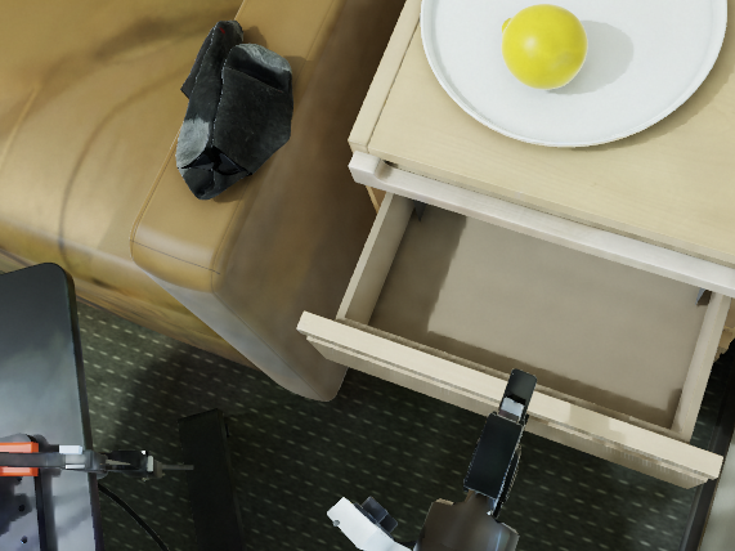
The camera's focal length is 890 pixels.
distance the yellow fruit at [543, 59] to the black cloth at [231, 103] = 11.1 in
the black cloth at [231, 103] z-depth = 32.0 in
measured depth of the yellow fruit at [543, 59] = 28.8 in
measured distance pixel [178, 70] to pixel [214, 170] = 16.7 in
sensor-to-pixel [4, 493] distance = 29.0 in
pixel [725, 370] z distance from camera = 55.1 in
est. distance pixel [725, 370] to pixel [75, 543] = 41.2 in
